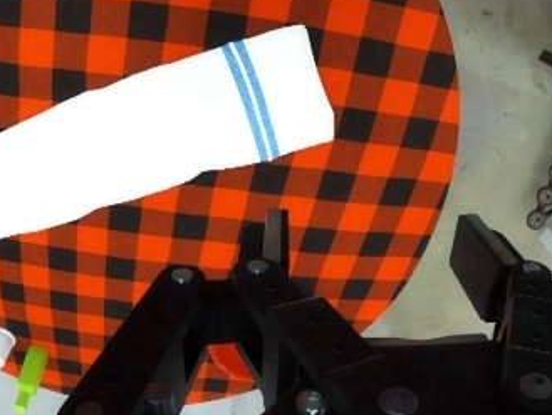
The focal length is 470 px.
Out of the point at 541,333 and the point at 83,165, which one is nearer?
the point at 541,333

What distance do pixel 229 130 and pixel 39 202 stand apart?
0.838ft

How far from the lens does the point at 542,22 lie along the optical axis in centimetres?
121.2

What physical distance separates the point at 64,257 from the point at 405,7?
1.703 ft

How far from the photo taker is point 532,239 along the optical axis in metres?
1.691

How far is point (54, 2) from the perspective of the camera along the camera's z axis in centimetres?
40.9

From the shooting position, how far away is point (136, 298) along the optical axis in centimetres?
62.8

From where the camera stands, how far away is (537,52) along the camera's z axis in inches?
49.84

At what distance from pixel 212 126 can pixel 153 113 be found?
0.213 feet

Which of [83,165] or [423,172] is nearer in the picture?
[83,165]

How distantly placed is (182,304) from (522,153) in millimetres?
1624

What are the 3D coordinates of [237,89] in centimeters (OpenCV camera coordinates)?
(-4.0, -12.1, 47.4)

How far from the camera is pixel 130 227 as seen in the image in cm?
56.3

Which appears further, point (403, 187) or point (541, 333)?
point (403, 187)

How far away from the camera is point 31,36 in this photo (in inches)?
16.72

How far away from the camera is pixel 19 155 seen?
0.493 metres

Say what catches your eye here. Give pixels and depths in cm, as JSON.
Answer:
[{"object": "green bottle", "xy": [34, 358], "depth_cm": 65.5}, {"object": "white towel", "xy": [160, 105], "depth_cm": 47.7}]

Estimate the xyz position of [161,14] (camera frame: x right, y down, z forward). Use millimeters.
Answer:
(-115, -189, 429)
